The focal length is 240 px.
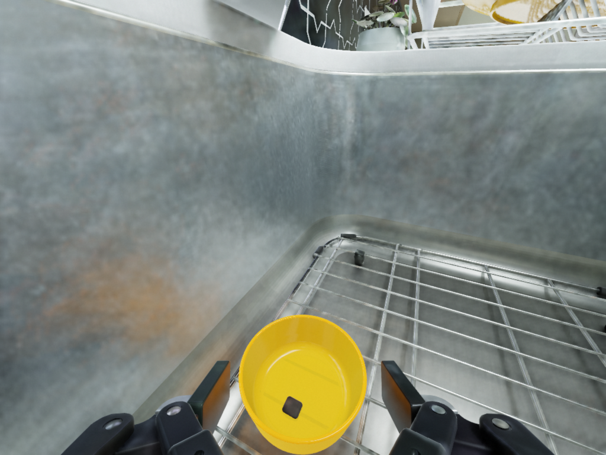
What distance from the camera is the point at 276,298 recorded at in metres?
0.231

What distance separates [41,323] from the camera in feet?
0.281

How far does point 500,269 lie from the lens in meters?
0.280

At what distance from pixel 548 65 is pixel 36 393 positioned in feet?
1.343

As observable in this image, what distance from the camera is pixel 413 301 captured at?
9.86 inches

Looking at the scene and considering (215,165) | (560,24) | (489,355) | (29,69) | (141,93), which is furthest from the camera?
(560,24)

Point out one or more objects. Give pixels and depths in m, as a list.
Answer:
- sink grid [359, 253]: 0.293 m

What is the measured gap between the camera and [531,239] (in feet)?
0.887

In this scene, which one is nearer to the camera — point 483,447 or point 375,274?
point 483,447

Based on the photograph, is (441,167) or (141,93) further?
(441,167)

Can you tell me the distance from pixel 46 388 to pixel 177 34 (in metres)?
0.160

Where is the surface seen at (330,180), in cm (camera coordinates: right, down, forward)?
(3.6, -6.2, 31.6)

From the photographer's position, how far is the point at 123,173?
10.3 centimetres

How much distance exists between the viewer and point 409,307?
0.803 feet

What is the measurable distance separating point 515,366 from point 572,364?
0.154 feet

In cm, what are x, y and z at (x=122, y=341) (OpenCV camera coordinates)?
(-8.5, 5.4, 11.2)

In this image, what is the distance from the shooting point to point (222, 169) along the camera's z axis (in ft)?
0.508

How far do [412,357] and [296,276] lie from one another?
0.130 meters
